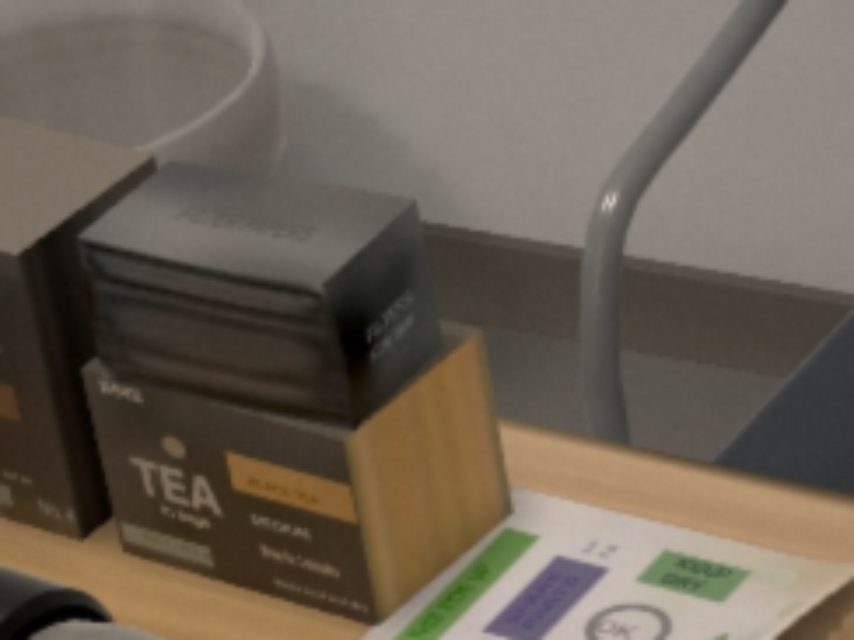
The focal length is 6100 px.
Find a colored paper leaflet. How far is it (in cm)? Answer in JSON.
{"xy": [687, 599], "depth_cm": 253.6}
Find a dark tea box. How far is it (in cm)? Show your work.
Location: (243, 477)
Edges: (112, 505), (503, 461)
Size in the image = √((503 − 112)² + (505 − 461)²) = 393 px
Physical size ≈ 17.1 cm
Depth = focal length × physical size / size in the image = 6100 × 17.1 / 393 = 265.4 cm
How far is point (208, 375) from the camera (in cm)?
253.5
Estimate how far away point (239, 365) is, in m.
2.521
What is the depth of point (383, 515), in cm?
253.6
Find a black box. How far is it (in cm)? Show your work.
Location: (309, 260)
Edges: (84, 269), (436, 321)
Size in the image = √((436 − 84)² + (321 − 269)²) = 356 px
Physical size ≈ 14.8 cm
Depth = focal length × physical size / size in the image = 6100 × 14.8 / 356 = 253.6 cm
